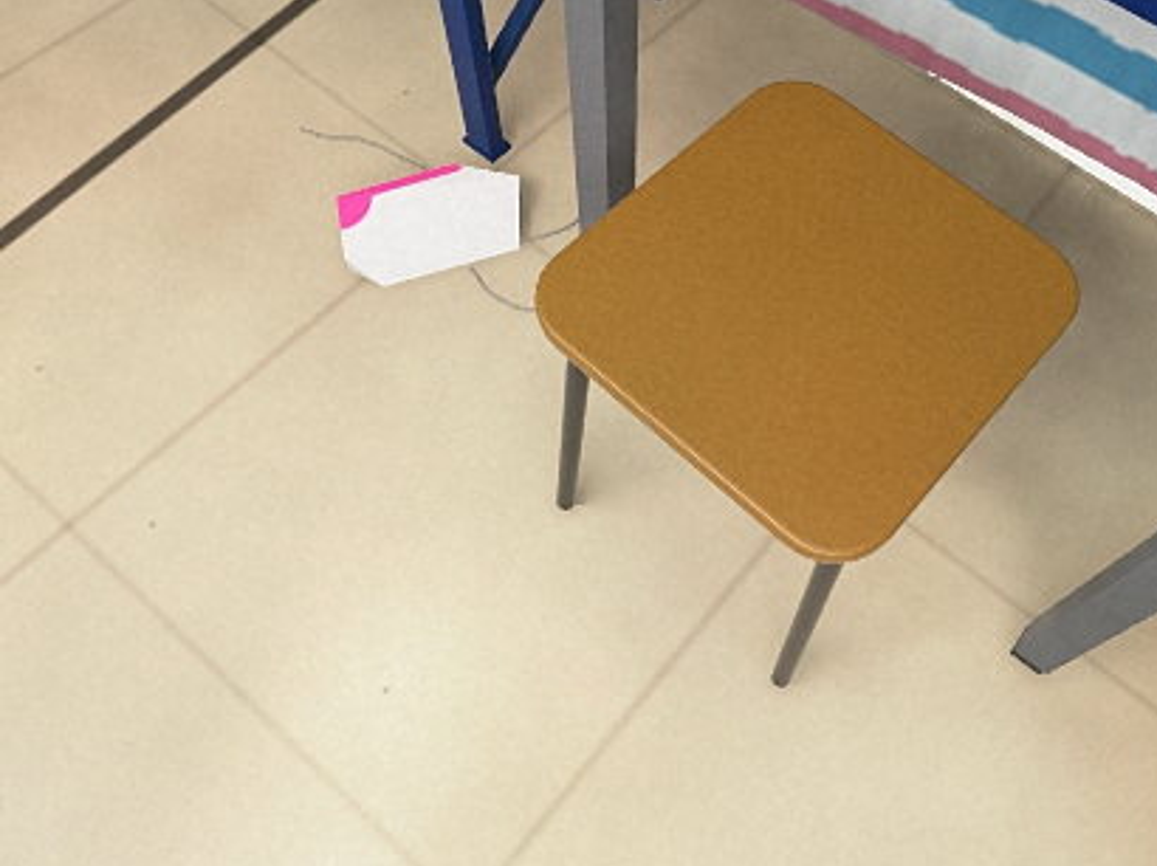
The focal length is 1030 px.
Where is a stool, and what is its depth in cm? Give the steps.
Pixel: (726, 269)
Edge pixels: (600, 220), (936, 483)
Apparent span = sqrt((936 - 600)^2 + (483 - 220)^2) = 427 px
Physical span ≈ 33.5 cm
Depth = focal length * physical span / apparent span = 1030 * 33.5 / 427 = 80.8 cm
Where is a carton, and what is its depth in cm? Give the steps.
Pixel: (419, 235)
Edge pixels: (344, 245), (521, 196)
Apparent span = sqrt((521 - 344)^2 + (245 - 196)^2) = 184 px
Physical span ≈ 22.7 cm
Depth = focal length * physical span / apparent span = 1030 * 22.7 / 184 = 127.1 cm
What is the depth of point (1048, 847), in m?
1.049
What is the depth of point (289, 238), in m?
1.315
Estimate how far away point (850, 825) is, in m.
1.044
